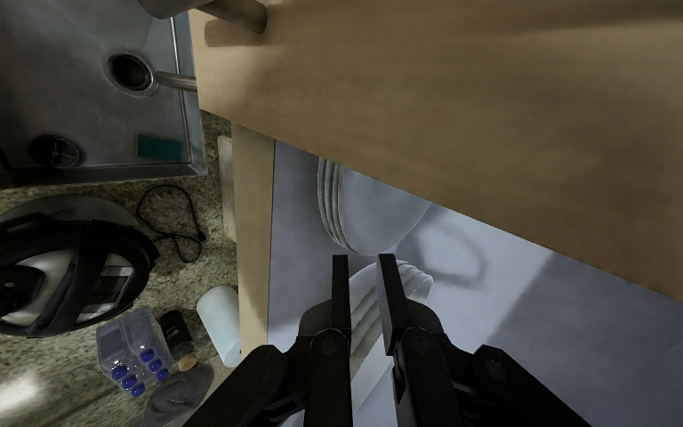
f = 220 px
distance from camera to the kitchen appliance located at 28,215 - 37.0 centimeters
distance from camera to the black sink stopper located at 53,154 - 55.7 centimeters
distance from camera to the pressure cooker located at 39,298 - 38.1 centimeters
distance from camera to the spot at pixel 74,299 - 37.6 centimeters
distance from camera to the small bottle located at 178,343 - 72.7 centimeters
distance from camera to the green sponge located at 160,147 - 70.9 centimeters
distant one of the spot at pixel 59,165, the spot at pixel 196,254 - The spot at pixel 196,254
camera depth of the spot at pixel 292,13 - 7.5 centimeters
